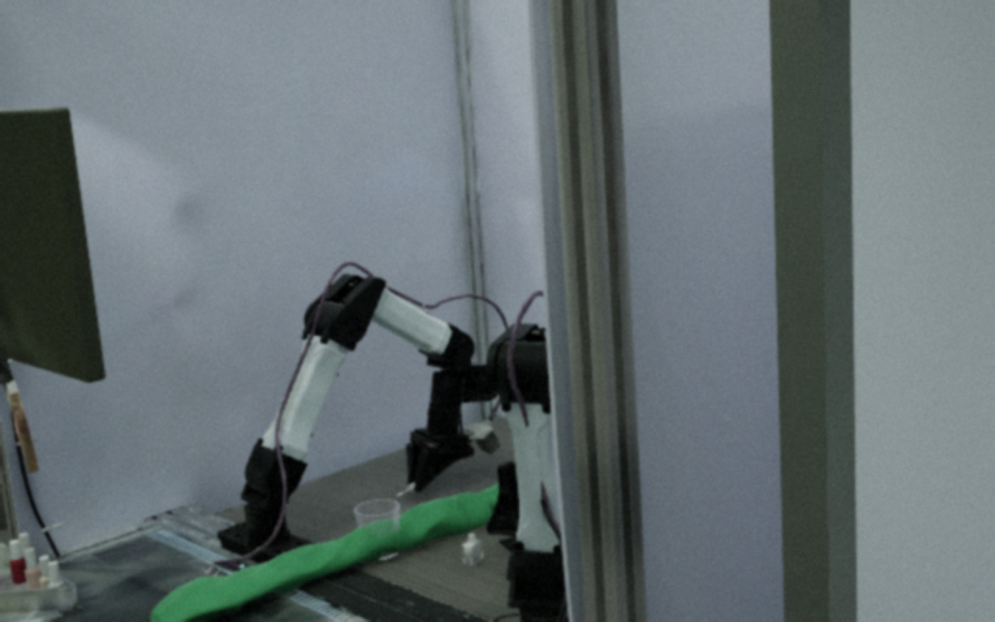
Input: Give your best guess for how wide the clear cup is. A rough figure will do. Write numbers in words.
Output: Seven centimetres
Input: Need depth of the clear cup from the camera. A rough figure will do. Write numbers in words.
Output: One hundred ninety-four centimetres
